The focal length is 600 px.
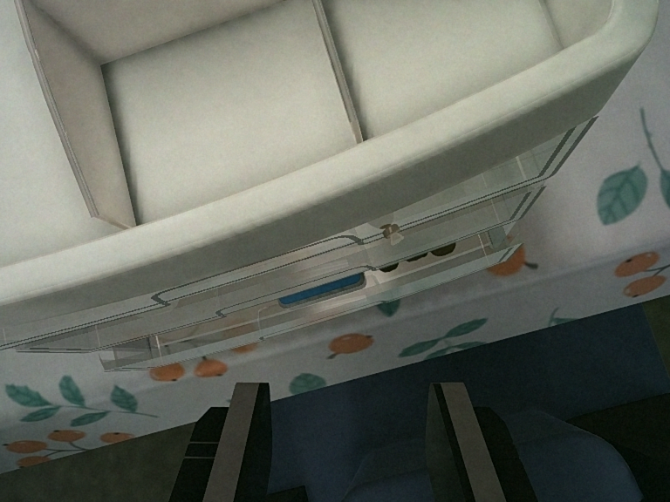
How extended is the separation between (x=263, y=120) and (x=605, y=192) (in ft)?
0.80

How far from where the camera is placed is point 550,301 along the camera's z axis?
361 millimetres

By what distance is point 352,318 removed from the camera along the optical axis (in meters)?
0.34

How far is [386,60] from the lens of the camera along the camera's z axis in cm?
15.2

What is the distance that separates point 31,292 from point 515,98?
0.359ft

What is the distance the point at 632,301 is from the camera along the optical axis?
15.00 inches

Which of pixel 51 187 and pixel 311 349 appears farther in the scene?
pixel 311 349

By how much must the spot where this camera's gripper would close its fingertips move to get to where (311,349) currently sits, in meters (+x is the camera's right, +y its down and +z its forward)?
(-0.017, 0.019, 0.225)

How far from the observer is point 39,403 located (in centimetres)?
35.5

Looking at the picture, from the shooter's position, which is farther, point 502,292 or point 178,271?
point 502,292

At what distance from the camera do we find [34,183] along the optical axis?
16.0 centimetres

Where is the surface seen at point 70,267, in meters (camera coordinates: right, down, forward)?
(-0.057, 0.003, 0.129)

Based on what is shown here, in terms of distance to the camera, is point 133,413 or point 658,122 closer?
point 658,122

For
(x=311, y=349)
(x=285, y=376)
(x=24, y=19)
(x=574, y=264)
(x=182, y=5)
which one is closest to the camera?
(x=24, y=19)

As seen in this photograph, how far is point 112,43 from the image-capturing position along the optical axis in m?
0.15

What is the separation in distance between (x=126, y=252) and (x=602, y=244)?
0.904 feet

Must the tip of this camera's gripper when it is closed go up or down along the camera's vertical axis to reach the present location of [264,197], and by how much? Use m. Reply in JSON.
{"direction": "up", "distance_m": 0.050}

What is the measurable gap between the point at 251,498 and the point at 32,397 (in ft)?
0.99

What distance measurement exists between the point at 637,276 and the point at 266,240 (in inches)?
11.47

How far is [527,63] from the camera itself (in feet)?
0.48

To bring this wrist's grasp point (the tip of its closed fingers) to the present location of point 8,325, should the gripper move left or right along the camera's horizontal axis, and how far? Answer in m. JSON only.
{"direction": "left", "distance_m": 0.089}

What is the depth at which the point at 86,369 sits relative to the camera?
35.4cm

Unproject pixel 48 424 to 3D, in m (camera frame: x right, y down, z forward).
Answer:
(-0.178, 0.108, 0.373)

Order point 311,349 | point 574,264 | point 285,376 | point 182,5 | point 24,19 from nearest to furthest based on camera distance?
point 24,19, point 182,5, point 574,264, point 311,349, point 285,376

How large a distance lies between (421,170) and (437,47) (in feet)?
0.13

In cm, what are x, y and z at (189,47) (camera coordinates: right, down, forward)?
(-3.9, -5.4, 16.0)

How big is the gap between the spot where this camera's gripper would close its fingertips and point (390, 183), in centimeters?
5.4
